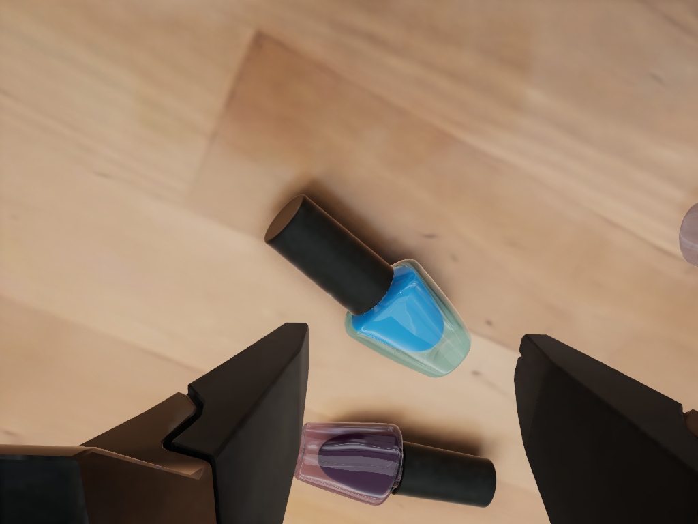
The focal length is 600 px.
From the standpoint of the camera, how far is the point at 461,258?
0.167 metres

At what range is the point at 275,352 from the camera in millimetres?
90

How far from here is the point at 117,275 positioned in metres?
0.163

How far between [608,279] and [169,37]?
5.21 inches

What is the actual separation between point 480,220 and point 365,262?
0.035 m

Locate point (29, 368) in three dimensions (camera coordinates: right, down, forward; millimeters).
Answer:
(-93, 31, 176)

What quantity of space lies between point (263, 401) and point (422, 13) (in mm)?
100

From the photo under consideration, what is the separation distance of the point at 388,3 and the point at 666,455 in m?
0.109

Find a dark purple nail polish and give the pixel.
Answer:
(354,473)

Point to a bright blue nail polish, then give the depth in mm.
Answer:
(427, 345), 158 mm

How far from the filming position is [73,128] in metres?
0.144

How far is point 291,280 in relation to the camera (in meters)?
0.167

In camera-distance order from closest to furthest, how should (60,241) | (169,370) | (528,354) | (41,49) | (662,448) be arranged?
(662,448) → (528,354) → (41,49) → (60,241) → (169,370)

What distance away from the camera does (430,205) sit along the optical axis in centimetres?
15.9

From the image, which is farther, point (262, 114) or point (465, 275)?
point (465, 275)

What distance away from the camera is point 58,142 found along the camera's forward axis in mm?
146

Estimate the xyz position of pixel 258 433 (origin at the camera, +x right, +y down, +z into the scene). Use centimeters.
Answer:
(-1.1, 2.1, 7.2)

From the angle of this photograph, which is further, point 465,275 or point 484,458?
point 484,458

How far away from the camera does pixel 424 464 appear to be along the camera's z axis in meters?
0.184
